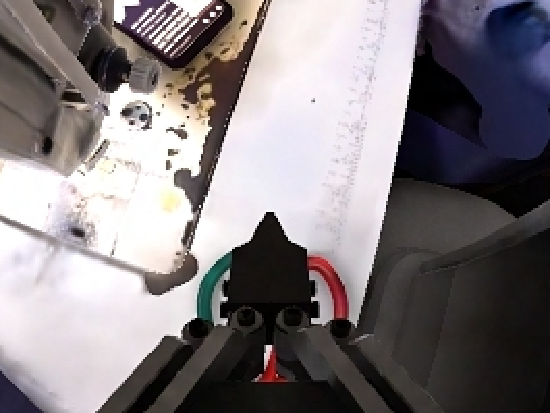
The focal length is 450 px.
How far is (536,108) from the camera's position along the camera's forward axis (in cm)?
40.4

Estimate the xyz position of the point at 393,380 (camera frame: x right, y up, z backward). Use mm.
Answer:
(26, -40, -93)

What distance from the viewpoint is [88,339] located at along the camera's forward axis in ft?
1.04

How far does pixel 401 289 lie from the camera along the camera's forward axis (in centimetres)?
71.6

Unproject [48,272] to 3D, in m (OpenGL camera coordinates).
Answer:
(-0.181, -0.056, -0.324)

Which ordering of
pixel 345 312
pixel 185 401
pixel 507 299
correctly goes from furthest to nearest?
1. pixel 345 312
2. pixel 507 299
3. pixel 185 401

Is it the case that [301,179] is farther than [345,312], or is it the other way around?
[301,179]

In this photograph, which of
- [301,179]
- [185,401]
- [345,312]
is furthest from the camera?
[301,179]

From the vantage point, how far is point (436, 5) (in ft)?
1.21

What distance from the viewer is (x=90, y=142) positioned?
256 mm

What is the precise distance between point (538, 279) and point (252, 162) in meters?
0.22

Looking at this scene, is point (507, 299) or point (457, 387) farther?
point (457, 387)

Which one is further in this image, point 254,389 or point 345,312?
point 345,312

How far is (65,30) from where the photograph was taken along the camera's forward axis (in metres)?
0.17

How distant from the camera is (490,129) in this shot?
1.237 feet

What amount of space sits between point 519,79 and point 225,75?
0.30 metres

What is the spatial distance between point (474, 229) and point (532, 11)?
556 mm

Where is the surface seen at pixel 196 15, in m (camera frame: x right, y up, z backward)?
(-0.068, 0.163, -0.353)

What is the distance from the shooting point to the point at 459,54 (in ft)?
1.22

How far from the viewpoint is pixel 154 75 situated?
0.733 ft

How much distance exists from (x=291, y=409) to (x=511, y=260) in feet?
0.83

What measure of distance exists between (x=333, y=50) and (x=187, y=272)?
217 mm

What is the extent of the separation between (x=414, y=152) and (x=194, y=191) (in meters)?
0.37
